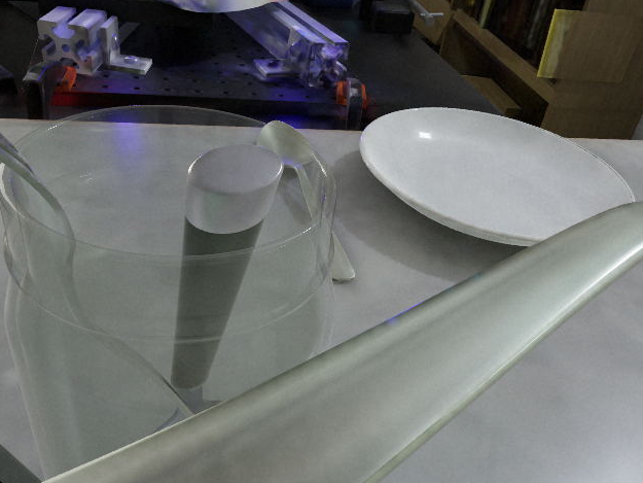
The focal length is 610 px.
1. distance from camera to the utensil seen at (357, 413)? Measure in millimetres. Number only.
43
2. Give the depth of the spot at (37, 182) relative to the camera. Measure in millimetres. Number only.
100
3. Is the white plate seen at (433, 151) less than 200 mm out from the lens?
no
4. need distance the white plate seen at (433, 151) to the spot at (37, 182)
Measure in millimetres. Number only.
407
5. Given 290 mm, is the spot at (478, 150) nearer the camera than that?
no
6. Which is farther out, the spot at (490, 468) or the spot at (214, 62)?
spot at (214, 62)
7. closer to camera: the spot at (519, 367) or the spot at (371, 227)?
spot at (519, 367)
8. distance camera the spot at (537, 332)
Measure in millimetres. Number only.
50
